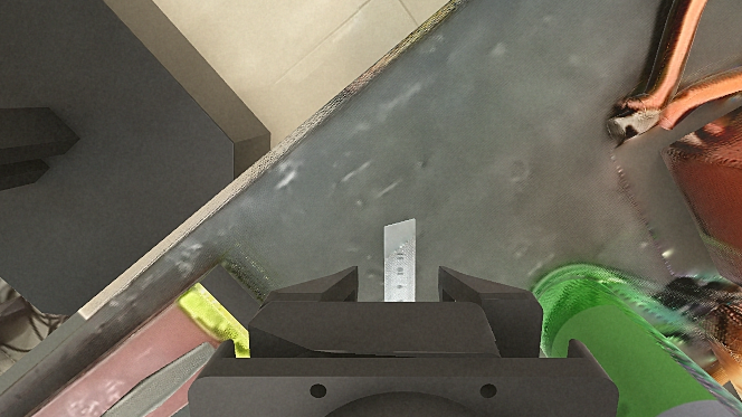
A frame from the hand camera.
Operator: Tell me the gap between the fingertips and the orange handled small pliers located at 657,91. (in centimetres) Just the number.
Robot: 16.4
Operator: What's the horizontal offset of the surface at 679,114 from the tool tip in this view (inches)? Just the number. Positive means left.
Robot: -5.6
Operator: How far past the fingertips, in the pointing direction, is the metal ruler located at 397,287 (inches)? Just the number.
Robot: 0.8
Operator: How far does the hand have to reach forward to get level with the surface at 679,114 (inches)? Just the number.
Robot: 0.2
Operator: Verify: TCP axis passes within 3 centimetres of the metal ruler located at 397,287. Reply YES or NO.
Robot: YES.
